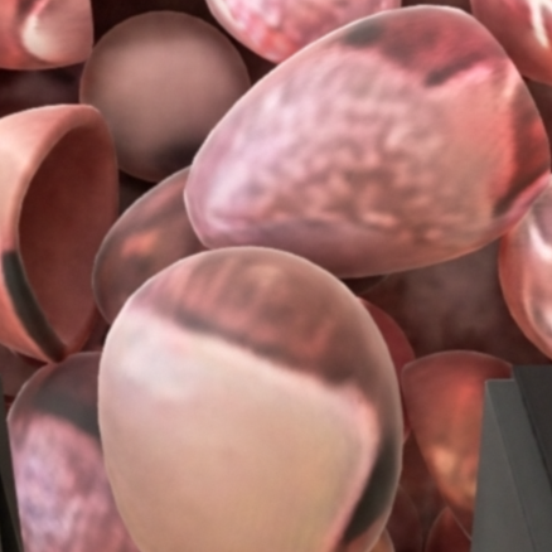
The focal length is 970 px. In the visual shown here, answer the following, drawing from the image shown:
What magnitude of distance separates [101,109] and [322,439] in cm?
8.0

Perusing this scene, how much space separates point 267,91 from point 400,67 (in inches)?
0.67

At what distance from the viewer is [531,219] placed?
12.9cm

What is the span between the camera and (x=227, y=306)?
10.4cm

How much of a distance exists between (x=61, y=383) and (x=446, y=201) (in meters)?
0.061

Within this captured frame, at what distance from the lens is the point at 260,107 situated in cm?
12.1

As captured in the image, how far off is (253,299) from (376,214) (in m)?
0.023

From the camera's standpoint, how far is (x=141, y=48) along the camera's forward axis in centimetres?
15.8

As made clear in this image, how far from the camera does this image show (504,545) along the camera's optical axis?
0.095 metres

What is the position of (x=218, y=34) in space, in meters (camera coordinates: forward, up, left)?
(0.164, 0.041, 0.010)

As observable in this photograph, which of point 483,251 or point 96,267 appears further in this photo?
point 483,251

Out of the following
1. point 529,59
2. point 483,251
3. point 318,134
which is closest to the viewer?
point 318,134

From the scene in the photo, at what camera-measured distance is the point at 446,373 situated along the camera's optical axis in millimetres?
148

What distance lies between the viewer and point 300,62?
0.124 m

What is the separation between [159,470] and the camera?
108 millimetres

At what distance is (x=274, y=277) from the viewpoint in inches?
4.20

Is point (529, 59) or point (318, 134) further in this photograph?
point (529, 59)

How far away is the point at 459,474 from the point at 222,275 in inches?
2.15

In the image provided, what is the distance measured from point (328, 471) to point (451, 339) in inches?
3.43

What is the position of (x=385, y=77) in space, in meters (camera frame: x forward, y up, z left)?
(0.119, 0.025, -0.014)

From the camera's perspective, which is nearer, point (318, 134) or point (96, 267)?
point (318, 134)

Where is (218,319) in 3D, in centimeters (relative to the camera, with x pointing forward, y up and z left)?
(10.3, -0.5, 0.6)

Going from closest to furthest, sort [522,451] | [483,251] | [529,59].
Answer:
[522,451], [529,59], [483,251]
